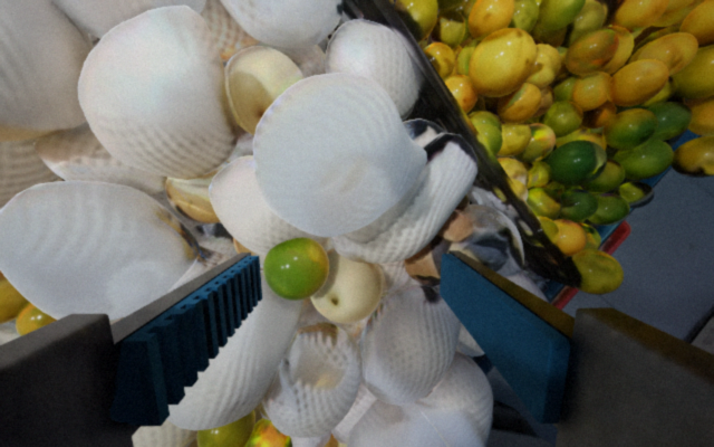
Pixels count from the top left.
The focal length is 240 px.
### From the tips of the fingers, how far forward along the approach axis is the white net-wrapped fruit at <307, 155>?
Options: 3.4in | 1.5in
1.5in

### What is the projected distance from the fingertips to point <509, 54> along the approach direction?
Options: 20.5in | 6.3in | 11.4in | 3.5in
6.3in

### how far to the small mandarin at <597, 48> from gripper tips in each direction
Options: left: 11.0in, up: 7.3in, forward: 8.6in | right: 11.0in, up: 7.3in, forward: 8.6in | right: 11.0in, down: 7.3in, forward: 8.6in | left: 11.0in, down: 7.3in, forward: 8.6in
right: 11.0in, up: 7.3in, forward: 8.6in

### How far sideways must you move the gripper to be aligned with the green mandarin at <304, 255>?
Options: left: 1.6in | right: 1.6in
left: 1.6in

### I need to line up with point <509, 54>. How far sideways?
Options: left: 5.7in | right: 5.7in
right: 5.7in

### The gripper should point straight at the white net-wrapped fruit at <307, 155>. How far must it move in each in-plane direction?
Options: right: 0.8in, down: 1.8in | right: 0.8in, up: 1.8in | left: 0.8in, up: 1.8in | left: 0.8in, down: 1.8in
left: 0.8in, up: 1.8in

### Relative to the gripper, how far over to the left or right is point <452, 88>?
Options: left: 4.3in | right: 4.3in
right: 4.3in

### Move the jaws to point at point <441, 412>: how far each way?
Options: right: 3.4in, down: 7.5in | left: 3.4in, down: 7.5in | left: 3.4in, up: 7.5in | right: 3.4in, up: 7.5in
right: 3.4in, down: 7.5in

